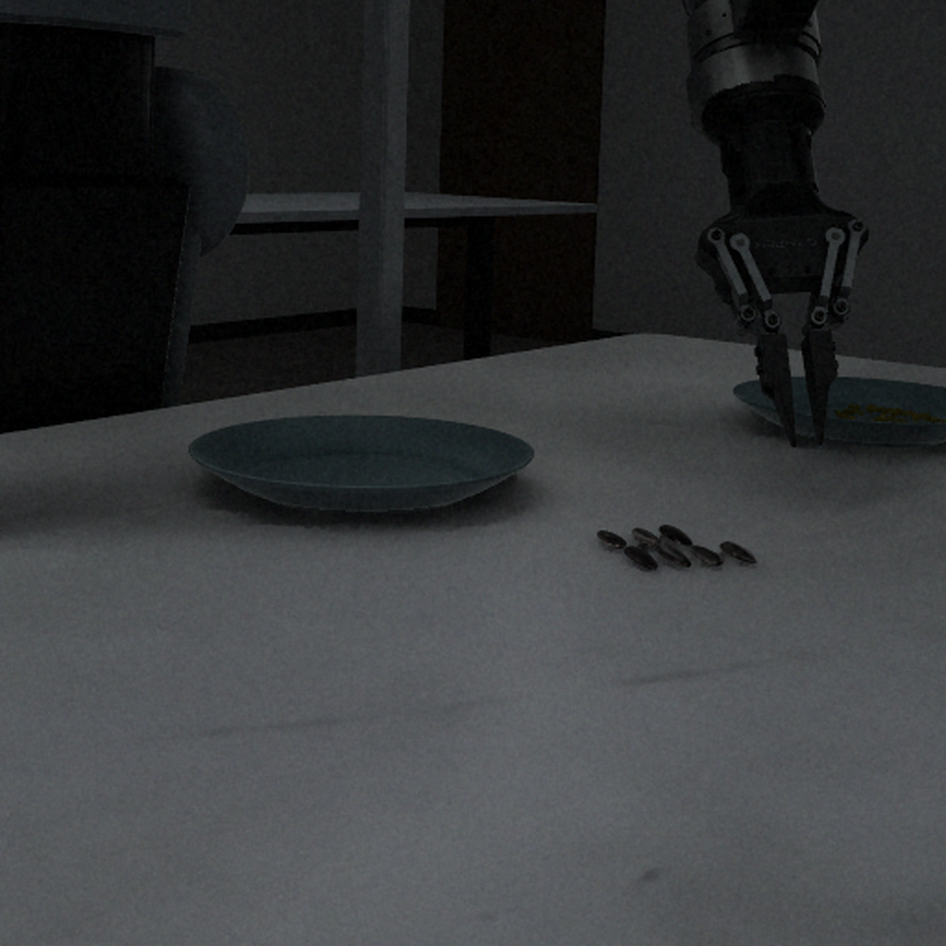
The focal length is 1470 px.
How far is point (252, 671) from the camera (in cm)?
51.6
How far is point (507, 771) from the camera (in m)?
0.442
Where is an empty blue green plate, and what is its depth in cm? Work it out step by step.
Position in the image: (292, 464)
Edge pixels: (200, 464), (528, 464)
Apparent size = 528 - 200 = 328 px
Physical size ≈ 17.0 cm
Distance = focal length · physical size / apparent size = 1470 · 17.0 / 328 = 76.2 cm
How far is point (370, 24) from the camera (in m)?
1.256
